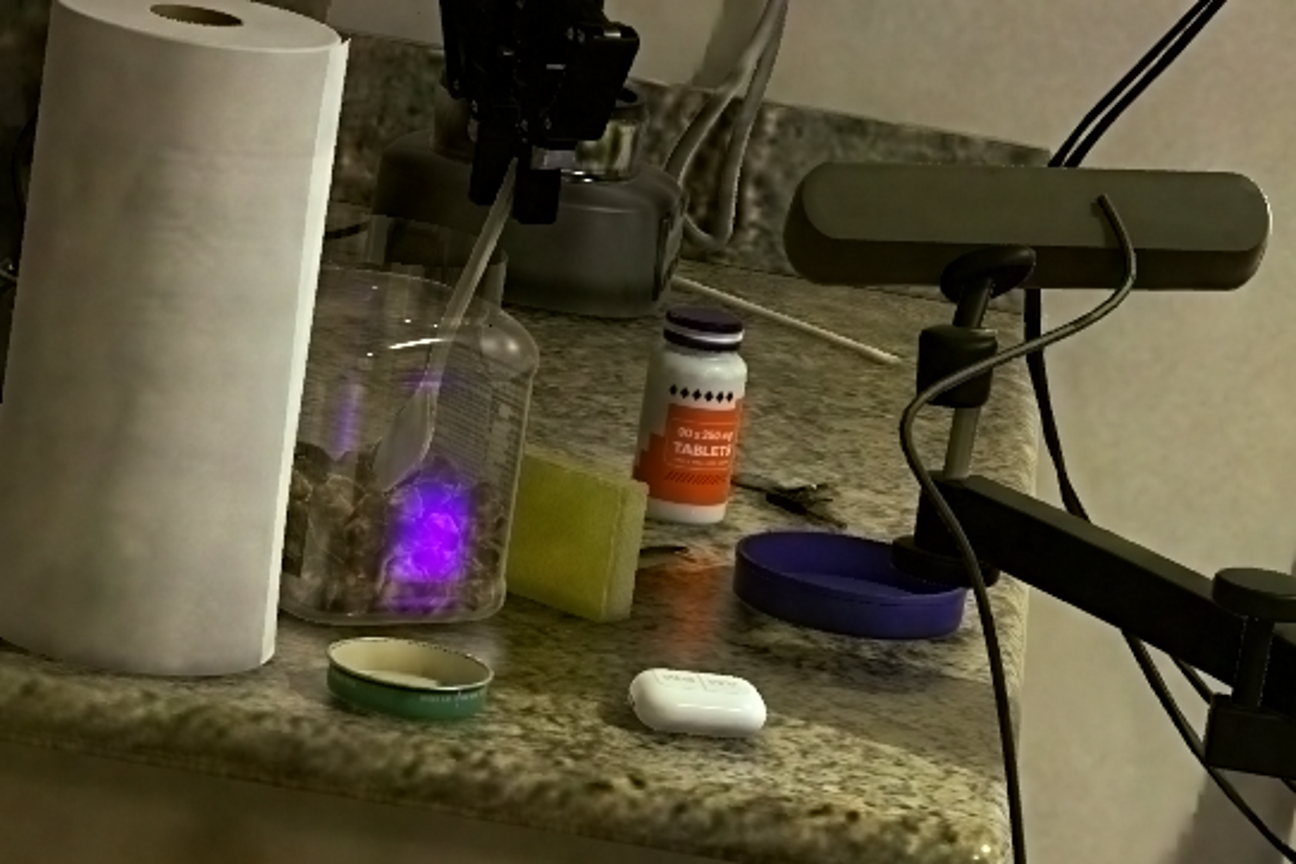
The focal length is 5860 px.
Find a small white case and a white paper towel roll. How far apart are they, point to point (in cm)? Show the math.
Small white case: pixel (662, 690), depth: about 261.1 cm
White paper towel roll: pixel (220, 223), depth: about 251.4 cm
Offset across the image: about 27.0 cm
Depth offset = 261.1 - 251.4 = 9.7 cm
Straight-line distance = sqrt(offset across the image^2 + depth offset^2) = sqrt(27.0^2 + 9.7^2) = 28.7 cm
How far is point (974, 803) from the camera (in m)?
2.594
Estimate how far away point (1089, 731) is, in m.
3.772
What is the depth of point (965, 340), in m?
2.097
